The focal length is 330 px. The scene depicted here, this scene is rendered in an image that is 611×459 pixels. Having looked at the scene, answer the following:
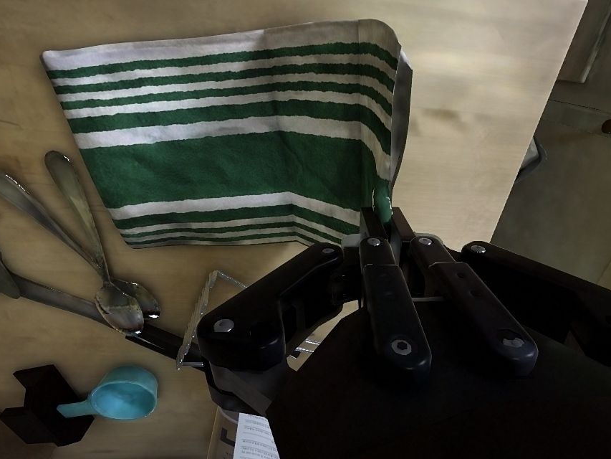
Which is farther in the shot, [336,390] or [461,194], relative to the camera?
[461,194]

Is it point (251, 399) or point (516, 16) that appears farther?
point (516, 16)

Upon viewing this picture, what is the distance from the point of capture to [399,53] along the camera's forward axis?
0.427ft

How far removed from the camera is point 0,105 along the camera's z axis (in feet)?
0.875

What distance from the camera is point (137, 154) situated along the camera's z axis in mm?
281

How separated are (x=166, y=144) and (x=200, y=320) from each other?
0.752ft

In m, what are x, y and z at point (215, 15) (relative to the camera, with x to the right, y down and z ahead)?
(-0.064, -0.154, 0.240)

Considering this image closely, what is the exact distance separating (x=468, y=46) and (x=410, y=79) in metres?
0.167

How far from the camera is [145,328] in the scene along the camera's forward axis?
1.205 ft

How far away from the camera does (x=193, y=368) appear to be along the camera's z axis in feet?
1.378

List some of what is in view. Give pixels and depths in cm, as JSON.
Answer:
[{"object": "spoon", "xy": [0, 186], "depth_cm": 29.0}, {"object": "turquoise measuring scoop", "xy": [132, 400], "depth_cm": 42.8}, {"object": "green striped towel", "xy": [308, 100], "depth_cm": 24.1}, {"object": "long utensil handle", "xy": [60, 300], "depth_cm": 35.6}]

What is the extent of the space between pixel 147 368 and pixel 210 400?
9.6 cm

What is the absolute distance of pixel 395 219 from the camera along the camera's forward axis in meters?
0.148

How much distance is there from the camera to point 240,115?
269 mm

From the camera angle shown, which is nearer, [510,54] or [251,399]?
[251,399]

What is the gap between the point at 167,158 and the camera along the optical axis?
11.18 inches

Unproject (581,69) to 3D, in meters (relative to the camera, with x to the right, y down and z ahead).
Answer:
(0.594, -0.342, 0.665)

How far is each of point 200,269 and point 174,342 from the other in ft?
0.309
